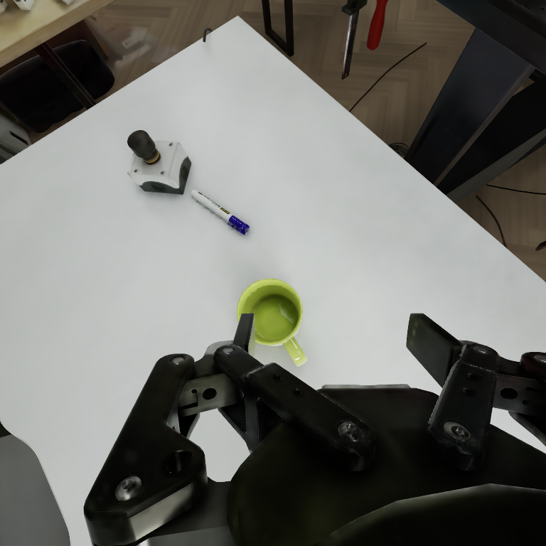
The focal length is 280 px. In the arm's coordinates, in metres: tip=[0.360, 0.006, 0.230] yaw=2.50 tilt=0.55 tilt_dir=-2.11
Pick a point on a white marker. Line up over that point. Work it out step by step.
White marker: at (195, 193)
Spot straight below the gripper: (307, 339)
Error right in the picture ≈ -0.194 m
Error up in the picture ≈ 0.260 m
Picture right, in the arm's axes = (cos(yaw), sin(yaw)) = (cos(2.50), sin(2.50)) = (-0.801, 0.598)
Picture up, in the arm's axes = (-sin(yaw), cos(yaw)) = (-0.598, -0.801)
Move = error right × picture right + error up × picture up = -0.194 × (-0.801, 0.598) + 0.260 × (-0.598, -0.801) = (0.000, -0.324) m
Goal = tip + move = (0.360, 0.006) + (0.000, -0.324) = (0.360, -0.318) m
Length of the move = √(0.000² + (-0.324)²) = 0.324 m
Already lined up (within 0.02 m)? 0.324 ≥ 0.02, so no
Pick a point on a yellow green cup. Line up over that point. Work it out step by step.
Yellow green cup: at (270, 312)
Spot straight below the gripper: (307, 339)
Error right in the picture ≈ -0.057 m
Error up in the picture ≈ 0.043 m
Picture right, in the arm's axes = (cos(yaw), sin(yaw)) = (cos(2.50), sin(2.50)) = (-0.801, 0.598)
Picture up, in the arm's axes = (-sin(yaw), cos(yaw)) = (-0.598, -0.801)
Move = error right × picture right + error up × picture up = -0.057 × (-0.801, 0.598) + 0.043 × (-0.598, -0.801) = (0.020, -0.069) m
Goal = tip + move = (0.360, 0.006) + (0.020, -0.069) = (0.380, -0.063) m
Length of the move = √(0.020² + (-0.069)²) = 0.072 m
Already lined up (within 0.02 m)? 0.072 ≥ 0.02, so no
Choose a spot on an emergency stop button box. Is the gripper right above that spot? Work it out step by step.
Emergency stop button box: at (172, 169)
Spot straight below the gripper: (307, 339)
Error right in the picture ≈ -0.221 m
Error up in the picture ≈ 0.281 m
Picture right, in the arm's axes = (cos(yaw), sin(yaw)) = (cos(2.50), sin(2.50)) = (-0.801, 0.598)
Picture up, in the arm's axes = (-sin(yaw), cos(yaw)) = (-0.598, -0.801)
Move = error right × picture right + error up × picture up = -0.221 × (-0.801, 0.598) + 0.281 × (-0.598, -0.801) = (0.009, -0.357) m
Goal = tip + move = (0.360, 0.006) + (0.009, -0.357) = (0.369, -0.351) m
Length of the move = √(0.009² + (-0.357)²) = 0.357 m
Lined up (within 0.02 m)? 0.357 ≥ 0.02, so no
